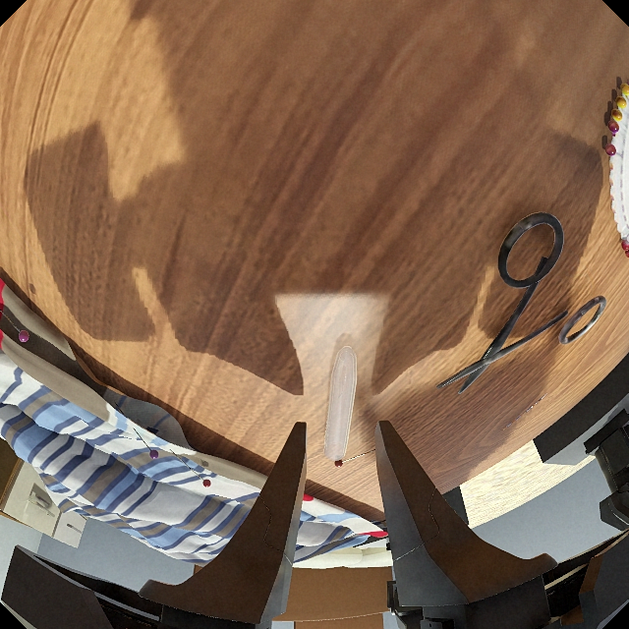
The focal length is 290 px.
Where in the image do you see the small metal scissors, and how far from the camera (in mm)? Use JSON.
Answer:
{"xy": [494, 353], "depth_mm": 99}

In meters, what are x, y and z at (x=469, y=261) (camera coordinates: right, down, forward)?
(0.047, -0.016, 0.079)

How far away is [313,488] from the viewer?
0.180 metres

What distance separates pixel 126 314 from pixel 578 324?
18.7 centimetres

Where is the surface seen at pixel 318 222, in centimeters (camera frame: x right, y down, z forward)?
(0.1, -2.4, 7.3)

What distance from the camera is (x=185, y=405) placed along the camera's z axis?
12.0cm

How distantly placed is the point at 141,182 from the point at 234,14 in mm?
50

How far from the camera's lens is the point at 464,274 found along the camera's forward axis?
0.269ft

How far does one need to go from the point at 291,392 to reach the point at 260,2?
0.126 m

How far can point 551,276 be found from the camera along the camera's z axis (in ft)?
0.267

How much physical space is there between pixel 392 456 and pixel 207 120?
110 mm

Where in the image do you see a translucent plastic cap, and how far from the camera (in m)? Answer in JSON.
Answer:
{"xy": [334, 441], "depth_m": 0.118}

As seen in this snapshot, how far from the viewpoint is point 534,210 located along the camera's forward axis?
0.223ft

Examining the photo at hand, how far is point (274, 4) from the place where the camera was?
0.128ft

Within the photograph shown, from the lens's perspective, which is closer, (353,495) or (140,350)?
(140,350)

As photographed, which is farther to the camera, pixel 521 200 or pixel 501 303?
pixel 501 303

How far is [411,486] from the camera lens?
0.075 m

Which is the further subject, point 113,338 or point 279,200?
point 113,338

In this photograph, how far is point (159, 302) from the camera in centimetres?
8.7
